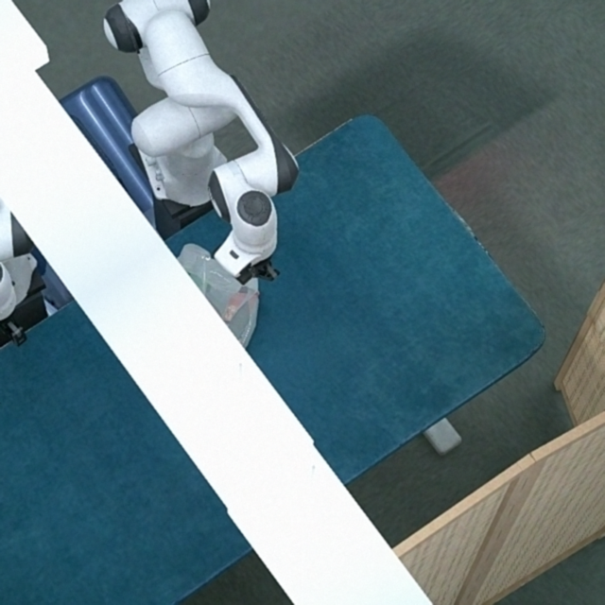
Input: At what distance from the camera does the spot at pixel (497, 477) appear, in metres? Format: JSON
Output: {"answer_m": 3.42}
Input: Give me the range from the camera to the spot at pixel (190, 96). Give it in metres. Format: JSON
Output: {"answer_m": 3.93}
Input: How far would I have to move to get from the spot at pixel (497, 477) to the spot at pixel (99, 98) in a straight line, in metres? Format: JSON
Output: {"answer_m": 2.04}
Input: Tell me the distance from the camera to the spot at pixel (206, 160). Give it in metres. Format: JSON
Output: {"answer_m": 4.45}
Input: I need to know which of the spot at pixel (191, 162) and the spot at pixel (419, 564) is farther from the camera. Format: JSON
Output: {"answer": "spot at pixel (191, 162)"}
